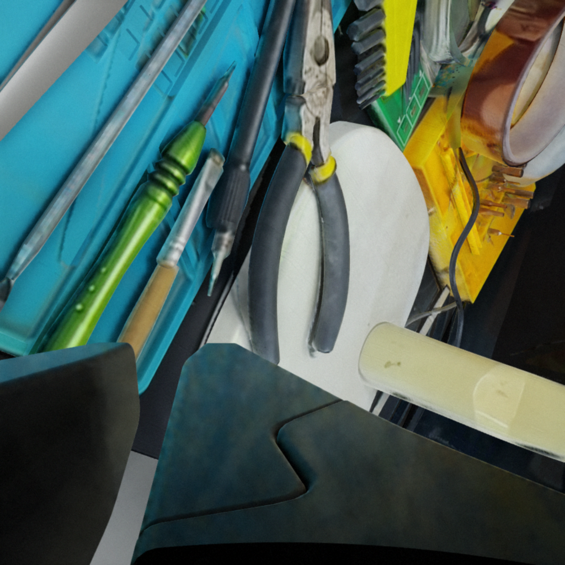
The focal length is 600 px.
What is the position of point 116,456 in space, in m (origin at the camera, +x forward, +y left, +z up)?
(0.064, 0.018, -0.018)

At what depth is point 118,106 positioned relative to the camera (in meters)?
0.162

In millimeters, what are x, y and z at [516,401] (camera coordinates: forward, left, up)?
(266, -103, -53)

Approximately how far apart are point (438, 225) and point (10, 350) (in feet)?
0.812

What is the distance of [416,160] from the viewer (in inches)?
11.92

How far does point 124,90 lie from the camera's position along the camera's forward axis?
167 mm

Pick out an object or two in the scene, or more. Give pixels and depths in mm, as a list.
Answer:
- black precision screwdriver (222, 201): 200 mm
- green precision screwdriver (141, 209): 169 mm
- brush (178, 240): 186 mm
- metal spudger (65, 198): 155 mm
- brown tape roll (502, 67): 257 mm
- needle nose pliers (311, 132): 215 mm

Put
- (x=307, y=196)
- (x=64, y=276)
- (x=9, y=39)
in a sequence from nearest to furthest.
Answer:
(x=9, y=39) → (x=64, y=276) → (x=307, y=196)

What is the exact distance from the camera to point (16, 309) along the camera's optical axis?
0.159 m

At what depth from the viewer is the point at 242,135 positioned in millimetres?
200

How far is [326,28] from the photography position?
211 millimetres

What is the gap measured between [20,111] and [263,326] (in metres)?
0.109

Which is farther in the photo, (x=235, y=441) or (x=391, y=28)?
(x=391, y=28)

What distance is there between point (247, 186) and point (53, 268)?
0.070m

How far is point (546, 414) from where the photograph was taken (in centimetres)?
25.9

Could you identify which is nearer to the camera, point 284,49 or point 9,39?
point 9,39

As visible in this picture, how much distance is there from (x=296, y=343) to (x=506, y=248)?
286 mm

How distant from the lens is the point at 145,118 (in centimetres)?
17.5
